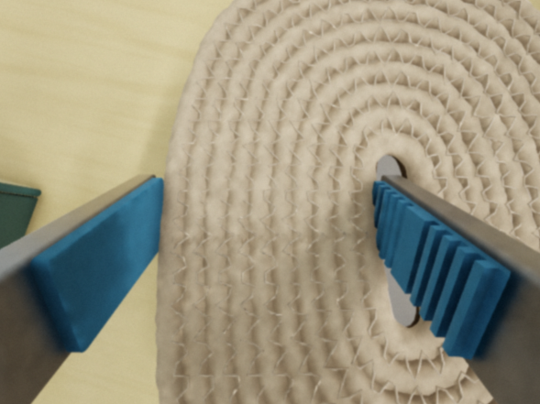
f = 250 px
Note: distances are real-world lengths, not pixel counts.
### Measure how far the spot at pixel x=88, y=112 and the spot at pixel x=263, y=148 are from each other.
About 17.8 cm.

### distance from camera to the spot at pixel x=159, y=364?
About 7.2 cm.

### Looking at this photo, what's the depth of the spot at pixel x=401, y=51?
About 9.1 cm.

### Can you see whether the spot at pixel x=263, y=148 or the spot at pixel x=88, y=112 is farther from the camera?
The spot at pixel x=88, y=112.

